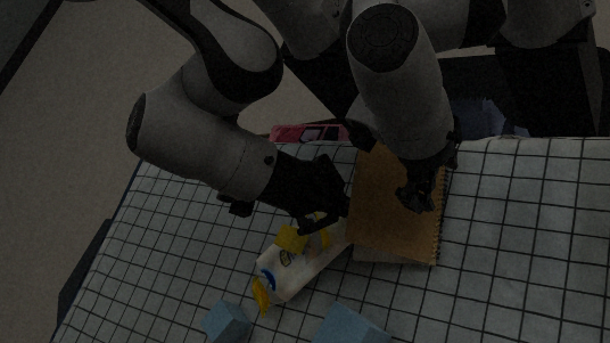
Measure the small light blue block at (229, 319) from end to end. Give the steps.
Real span ~ 7.2 cm
Opposite edges: (210, 341), (240, 307)
Span in pixels = sqrt((240 - 210)**2 + (341 - 307)**2) = 45 px
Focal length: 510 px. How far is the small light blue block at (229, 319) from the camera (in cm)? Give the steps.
Distance = focal length * real span / span in pixels = 510 * 7.2 / 45 = 81.6 cm
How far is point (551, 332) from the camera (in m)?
0.645
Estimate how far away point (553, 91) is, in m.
0.970
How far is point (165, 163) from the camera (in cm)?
60.4
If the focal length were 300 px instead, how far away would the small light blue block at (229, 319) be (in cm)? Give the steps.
Distance = focal length * real span / span in pixels = 300 * 7.2 / 45 = 48.0 cm
